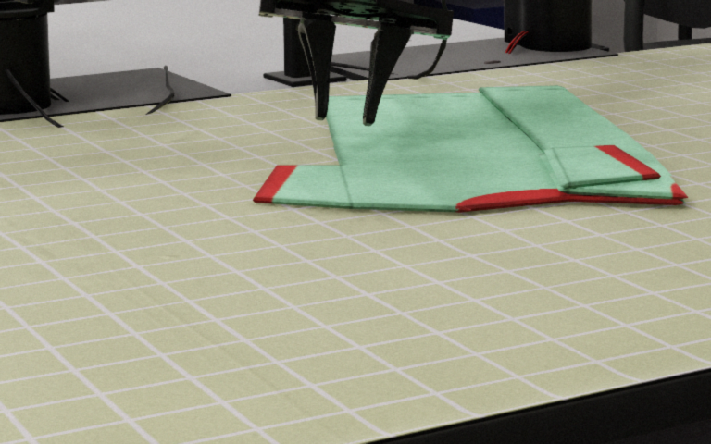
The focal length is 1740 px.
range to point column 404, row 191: 1.2 m.
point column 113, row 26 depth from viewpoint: 2.0 m.
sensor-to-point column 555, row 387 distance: 0.8 m.
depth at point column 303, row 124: 1.4 m.
